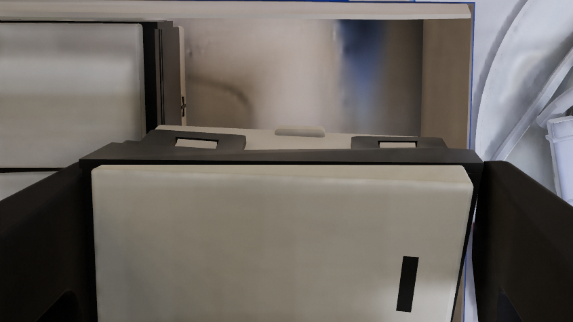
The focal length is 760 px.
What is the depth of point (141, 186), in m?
0.074
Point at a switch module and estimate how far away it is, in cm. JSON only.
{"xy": [365, 211], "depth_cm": 7.3}
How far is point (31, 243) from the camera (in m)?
0.066
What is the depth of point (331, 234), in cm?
7.3
